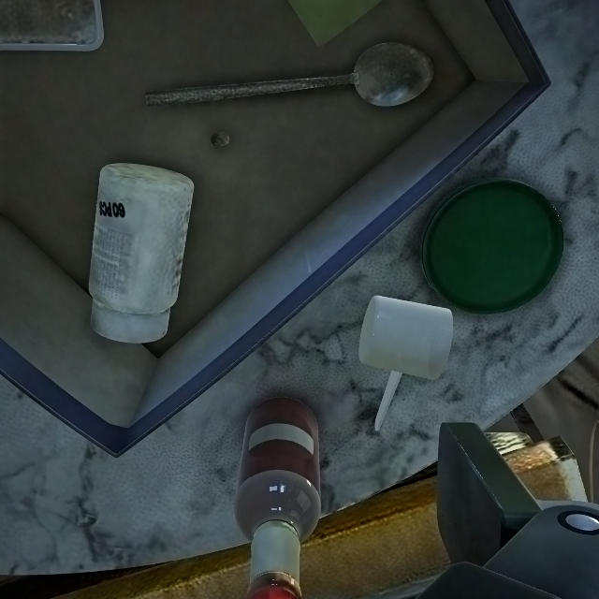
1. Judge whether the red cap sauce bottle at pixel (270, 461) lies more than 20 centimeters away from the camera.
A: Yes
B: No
A
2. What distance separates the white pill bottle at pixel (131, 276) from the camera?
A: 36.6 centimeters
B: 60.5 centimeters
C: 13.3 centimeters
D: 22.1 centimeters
A
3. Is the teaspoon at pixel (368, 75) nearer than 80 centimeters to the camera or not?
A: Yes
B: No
A
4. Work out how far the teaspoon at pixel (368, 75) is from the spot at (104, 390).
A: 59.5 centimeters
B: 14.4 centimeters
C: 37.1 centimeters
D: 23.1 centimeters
D
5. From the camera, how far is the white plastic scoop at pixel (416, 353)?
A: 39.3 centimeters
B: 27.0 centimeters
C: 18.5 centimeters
A
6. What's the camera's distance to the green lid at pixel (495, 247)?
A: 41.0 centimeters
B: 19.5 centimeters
A
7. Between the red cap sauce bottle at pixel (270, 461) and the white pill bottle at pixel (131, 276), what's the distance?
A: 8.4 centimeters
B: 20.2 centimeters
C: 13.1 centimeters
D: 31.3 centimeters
C
